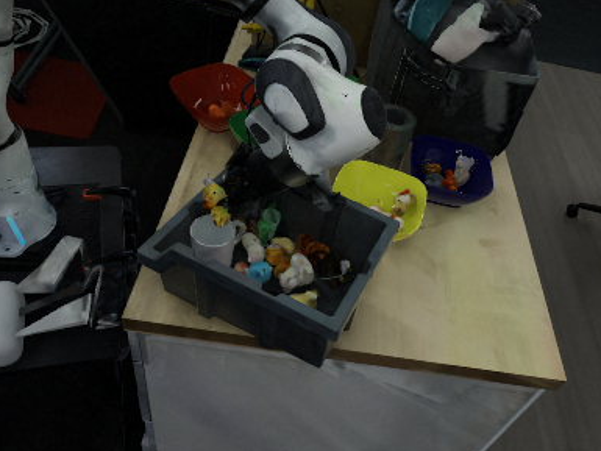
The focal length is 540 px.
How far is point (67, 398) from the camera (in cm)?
167.2
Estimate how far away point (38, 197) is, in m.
1.039
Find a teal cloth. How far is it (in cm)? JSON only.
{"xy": [425, 16], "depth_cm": 120.4}
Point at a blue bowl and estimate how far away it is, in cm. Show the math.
Pixel: (431, 149)
Edges: (410, 165), (493, 181)
Span in pixels = √((493 − 410)² + (181 − 165)²) = 85 px
Real span ≈ 19.8 cm
Depth = focal length × real span / span in pixels = 540 × 19.8 / 85 = 125.8 cm
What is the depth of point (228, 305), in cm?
89.9
